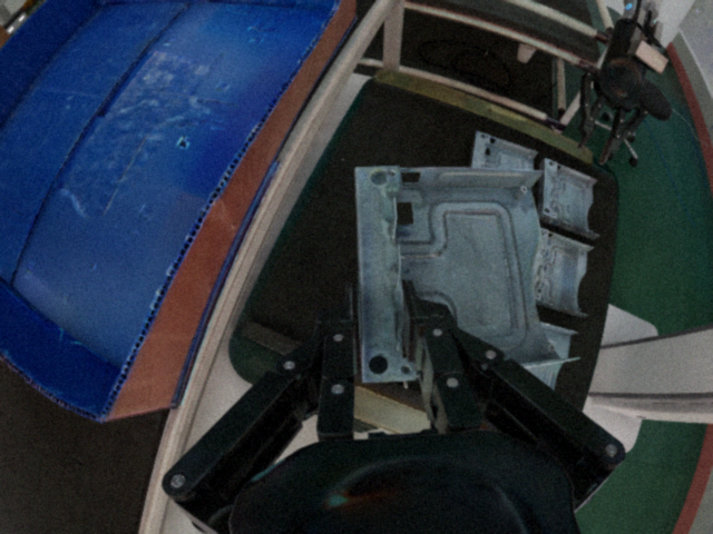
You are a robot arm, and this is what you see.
[INFO] measured distance the silver metal accessory at (565, 195) to the spot at pixel (68, 59): 823 millimeters
[INFO] camera depth of the silver metal accessory at (565, 195): 487 millimeters
[INFO] the spot at pixel (246, 506) observed depth: 55 millimeters
[INFO] the spot at pixel (68, 59) camera distance: 308 millimeters
